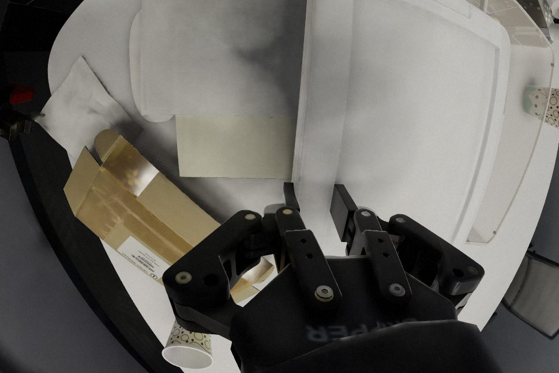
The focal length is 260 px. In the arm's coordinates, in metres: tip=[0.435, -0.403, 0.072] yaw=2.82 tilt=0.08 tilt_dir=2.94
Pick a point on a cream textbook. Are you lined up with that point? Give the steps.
Cream textbook: at (203, 157)
Spot straight below the gripper: (286, 146)
Error right in the image ≈ -0.092 m
Error up in the image ≈ -0.015 m
Image right, in the arm's axes = (cos(yaw), sin(yaw)) = (cos(2.82), sin(2.82)) = (-0.949, 0.316)
Image up, in the arm's axes = (-sin(yaw), cos(yaw)) = (-0.316, -0.949)
Move = error right · image right + error up · image up = -0.092 · (-0.949, 0.316) + (-0.015) · (-0.316, -0.949) = (0.092, -0.015) m
New position = tip + move = (0.435, -0.403) + (0.092, -0.015) = (0.527, -0.418) m
Distance to move = √(0.092² + (-0.015)²) = 0.093 m
Lined up (within 0.02 m)? 0.093 ≥ 0.02, so no
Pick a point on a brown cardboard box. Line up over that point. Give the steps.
Brown cardboard box: at (123, 222)
Spot straight below the gripper: (286, 146)
Error right in the image ≈ -0.202 m
Error up in the image ≈ -0.094 m
Image right, in the arm's axes = (cos(yaw), sin(yaw)) = (cos(2.82), sin(2.82)) = (-0.949, 0.316)
Image up, in the arm's axes = (-sin(yaw), cos(yaw)) = (-0.316, -0.949)
Move = error right · image right + error up · image up = -0.202 · (-0.949, 0.316) + (-0.094) · (-0.316, -0.949) = (0.221, 0.025) m
New position = tip + move = (0.435, -0.403) + (0.221, 0.025) = (0.656, -0.378) m
Distance to move = √(0.221² + 0.025²) = 0.222 m
Lined up before moving (within 0.02 m)? 0.222 ≥ 0.02, so no
